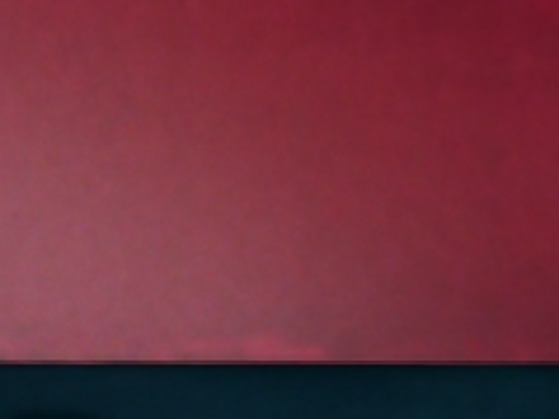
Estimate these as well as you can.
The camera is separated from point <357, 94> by ten centimetres.
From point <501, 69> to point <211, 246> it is four centimetres.
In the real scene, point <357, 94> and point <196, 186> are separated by two centimetres, point to point.
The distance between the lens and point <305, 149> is ten centimetres.
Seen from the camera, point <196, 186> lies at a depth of ten centimetres.
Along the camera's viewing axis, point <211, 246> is ten centimetres out.
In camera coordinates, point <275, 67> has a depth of ten centimetres.
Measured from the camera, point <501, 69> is ten centimetres away.
